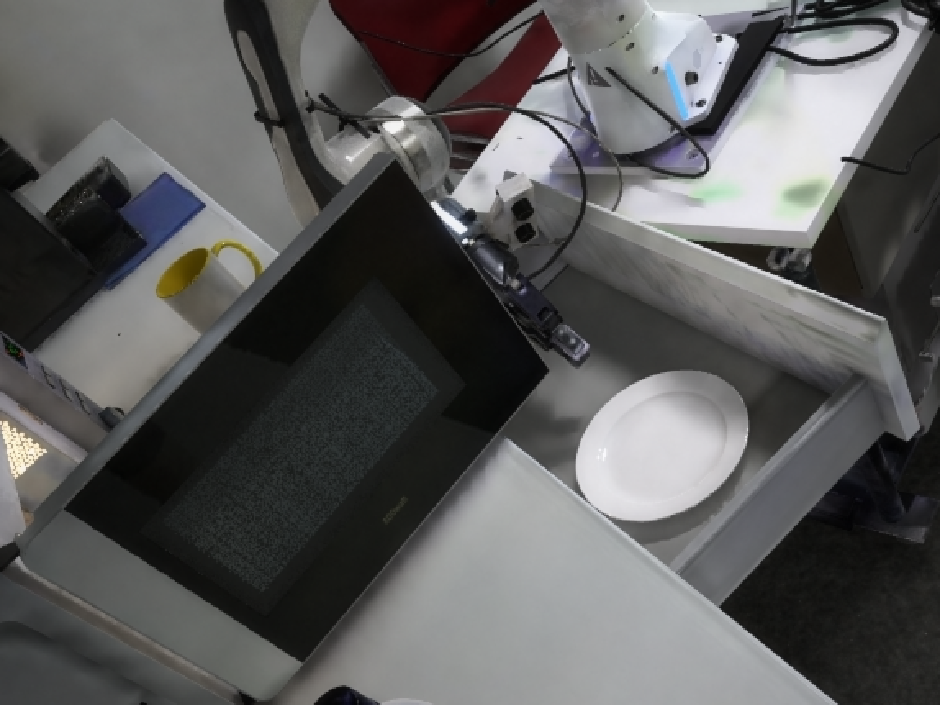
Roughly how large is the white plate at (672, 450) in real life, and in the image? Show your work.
True span ~ 18.9 cm
Edges: (579, 487), (744, 404)
Span in pixels = sqrt((744 - 579)**2 + (487 - 404)**2) = 185 px
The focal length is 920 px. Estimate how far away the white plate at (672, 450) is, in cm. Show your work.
Distance from the camera = focal length * true span / span in pixels = 920 * 18.9 / 185 = 94.0 cm
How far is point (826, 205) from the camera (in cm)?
100.5
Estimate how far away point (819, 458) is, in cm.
82.9
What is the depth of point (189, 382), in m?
0.600
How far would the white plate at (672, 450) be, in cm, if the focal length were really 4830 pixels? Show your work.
Distance from the camera = focal length * true span / span in pixels = 4830 * 18.9 / 185 = 493.4 cm
